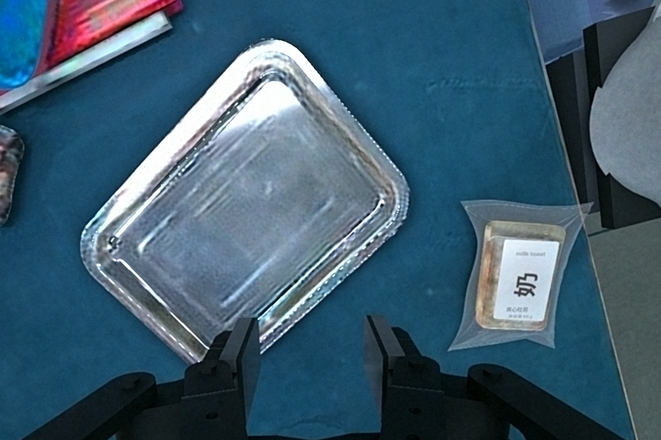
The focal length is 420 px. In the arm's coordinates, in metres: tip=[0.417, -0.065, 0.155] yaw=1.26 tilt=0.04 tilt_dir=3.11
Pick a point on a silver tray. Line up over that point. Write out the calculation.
Silver tray: at (268, 243)
Spot straight below the gripper: (312, 241)
Gap right in the image ~ -0.041 m
Gap up in the image ~ -0.001 m
Image right, in the arm's axes = (cos(yaw), sin(yaw)) = (cos(1.26), sin(1.26)) = (0.306, 0.952)
Image up, in the arm's axes = (-sin(yaw), cos(yaw)) = (-0.952, 0.306)
Move = gap right * image right + gap up * image up = -0.041 * (0.306, 0.952) + (-0.001) * (-0.952, 0.306) = (-0.012, -0.039) m
Goal = tip + move = (0.417, -0.065) + (-0.012, -0.039) = (0.405, -0.104) m
Distance to move = sqrt((-0.012)**2 + (-0.039)**2) = 0.041 m
Lined up already (within 0.02 m)? 0.041 >= 0.02, so no
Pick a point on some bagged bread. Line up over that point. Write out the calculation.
Bagged bread: at (525, 307)
Spot straight below the gripper: (312, 241)
Gap right in the image ~ 0.184 m
Gap up in the image ~ -0.055 m
Image right, in the arm's axes = (cos(yaw), sin(yaw)) = (cos(1.26), sin(1.26)) = (0.306, 0.952)
Image up, in the arm's axes = (-sin(yaw), cos(yaw)) = (-0.952, 0.306)
Move = gap right * image right + gap up * image up = 0.184 * (0.306, 0.952) + (-0.055) * (-0.952, 0.306) = (0.109, 0.158) m
Goal = tip + move = (0.417, -0.065) + (0.109, 0.158) = (0.526, 0.093) m
Distance to move = sqrt(0.109**2 + 0.158**2) = 0.192 m
Lined up already (within 0.02 m)? 0.192 >= 0.02, so no
